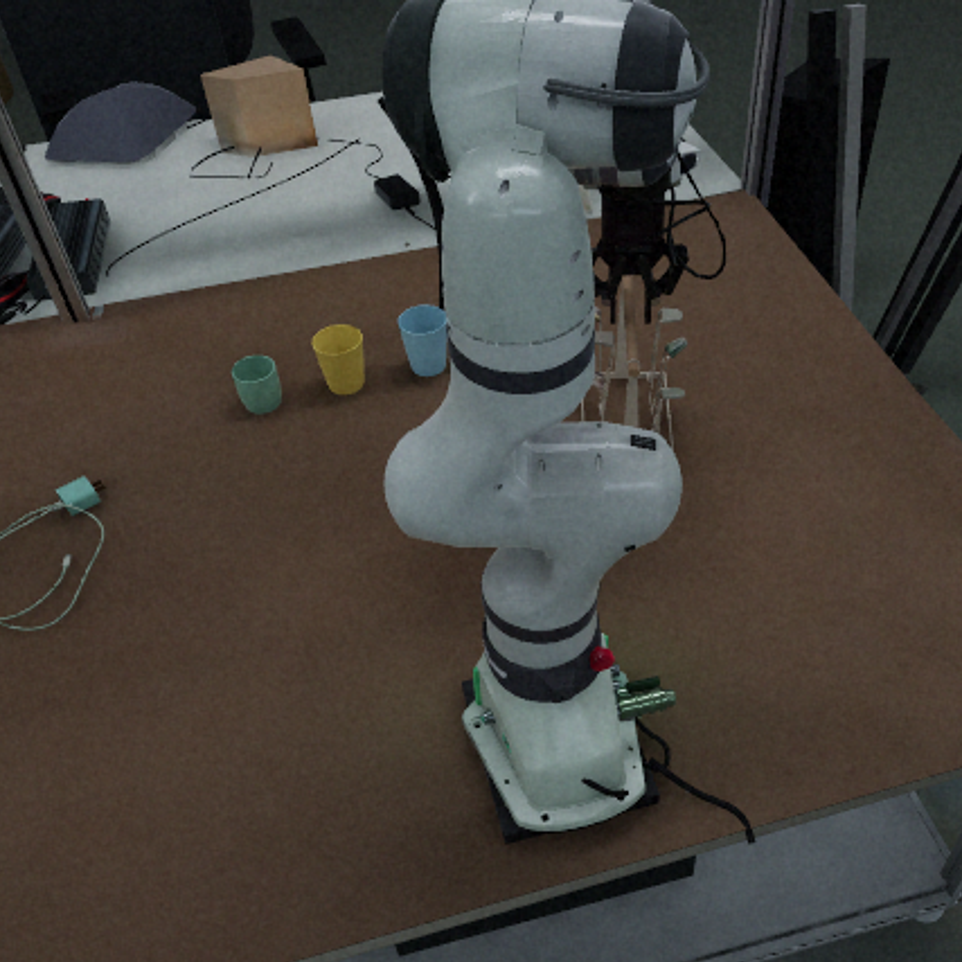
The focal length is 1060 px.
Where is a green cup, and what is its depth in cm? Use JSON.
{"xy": [257, 397], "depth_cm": 153.7}
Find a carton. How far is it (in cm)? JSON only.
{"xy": [251, 113], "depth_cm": 206.5}
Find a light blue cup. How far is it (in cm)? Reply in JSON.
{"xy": [415, 321], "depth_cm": 159.9}
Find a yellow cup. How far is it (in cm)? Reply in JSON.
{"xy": [345, 375], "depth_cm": 155.3}
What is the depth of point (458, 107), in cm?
70.3
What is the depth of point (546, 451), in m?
0.871
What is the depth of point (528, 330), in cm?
73.0
